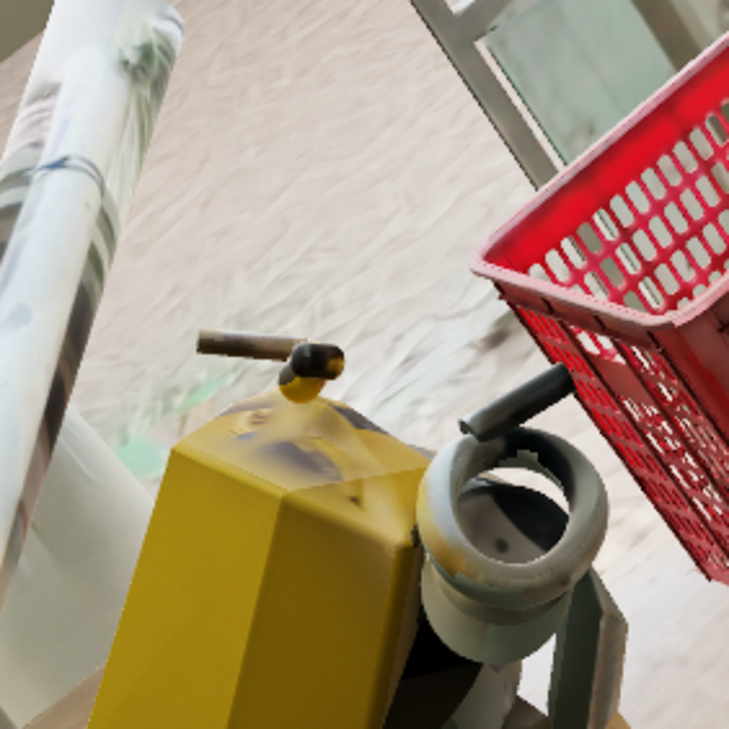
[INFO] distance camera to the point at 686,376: 296 centimetres
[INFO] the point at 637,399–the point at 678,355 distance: 20 centimetres
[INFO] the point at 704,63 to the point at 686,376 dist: 47 centimetres
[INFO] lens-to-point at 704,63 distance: 332 centimetres
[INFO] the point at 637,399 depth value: 312 centimetres
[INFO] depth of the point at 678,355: 293 centimetres
